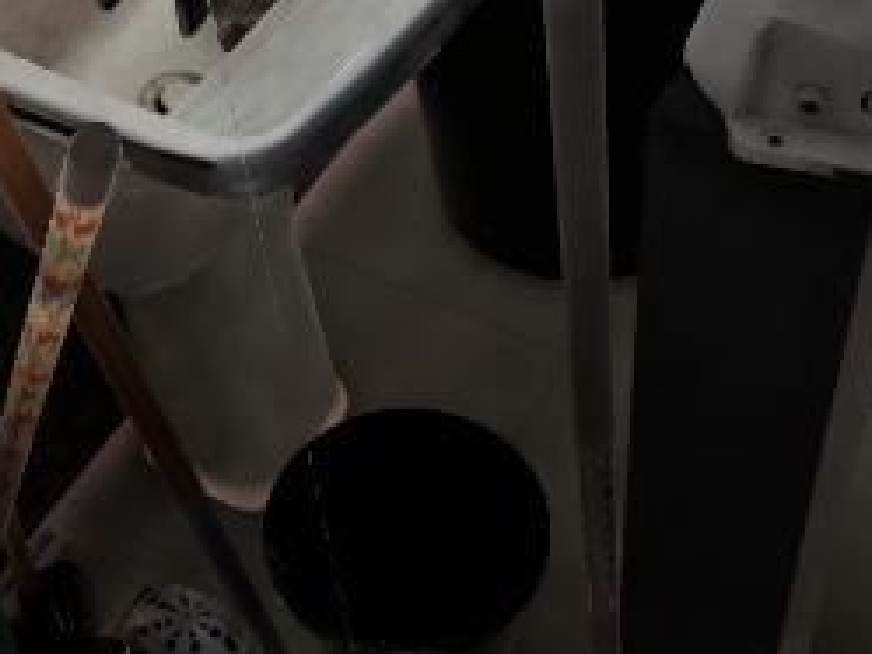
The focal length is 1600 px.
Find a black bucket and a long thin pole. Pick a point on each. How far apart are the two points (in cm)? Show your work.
Black bucket: at (428, 648), depth ≈ 137.4 cm
Long thin pole: at (583, 12), depth ≈ 63.3 cm
Difference in the image plane ≈ 43.9 cm
Depth difference = 137.4 - 63.3 = 74.1 cm
Straight-line distance = sqrt(difference in the image plane^2 + depth difference^2) = sqrt(43.9^2 + 74.1^2) = 86.1 cm
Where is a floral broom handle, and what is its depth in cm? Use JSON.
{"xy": [68, 243], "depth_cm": 79.7}
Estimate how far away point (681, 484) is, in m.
1.238
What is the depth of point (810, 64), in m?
0.885
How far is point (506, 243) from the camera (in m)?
1.937
